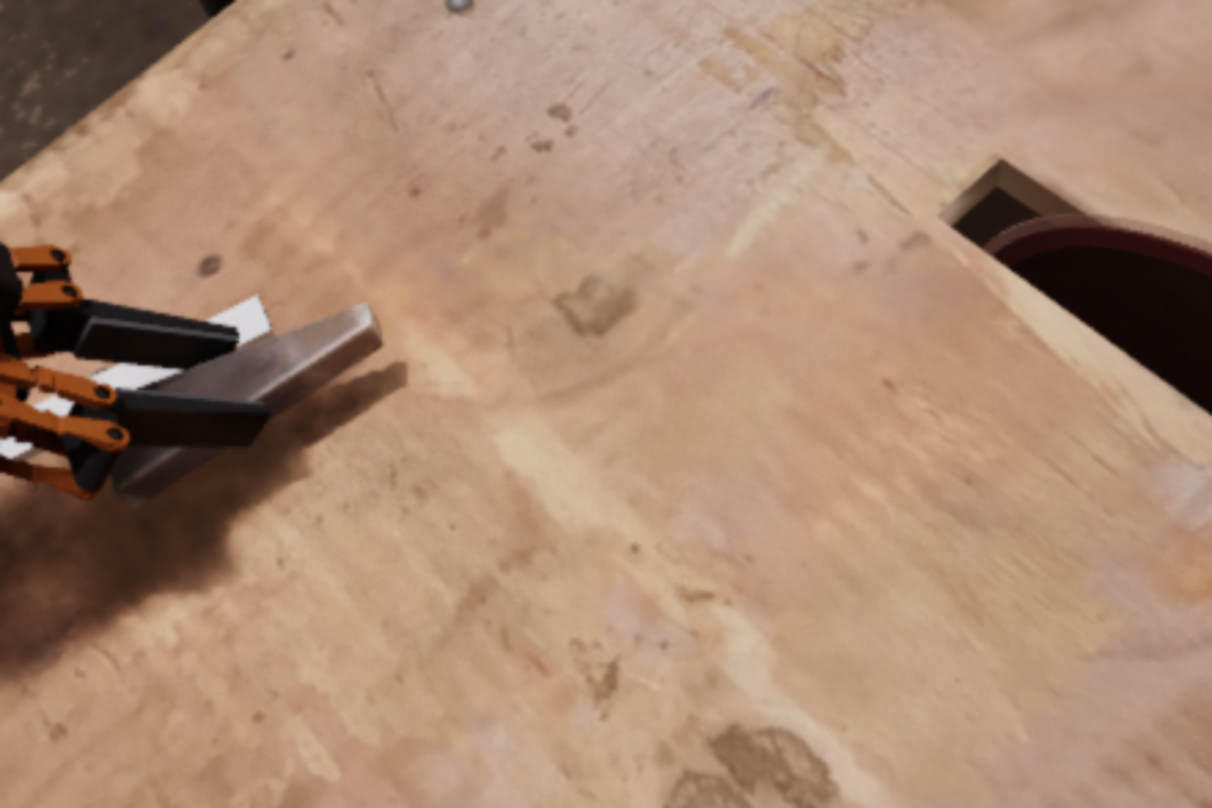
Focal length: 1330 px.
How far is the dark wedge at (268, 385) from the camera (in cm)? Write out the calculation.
True span ~ 3.0 cm
Edge pixels: (253, 343), (279, 414)
Span in pixels = sqrt((279 - 253)**2 + (414 - 343)**2) = 76 px
Distance = focal length * true span / span in pixels = 1330 * 3.0 / 76 = 52.5 cm
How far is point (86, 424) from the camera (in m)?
0.455
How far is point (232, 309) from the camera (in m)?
0.596
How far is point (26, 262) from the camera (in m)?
0.487
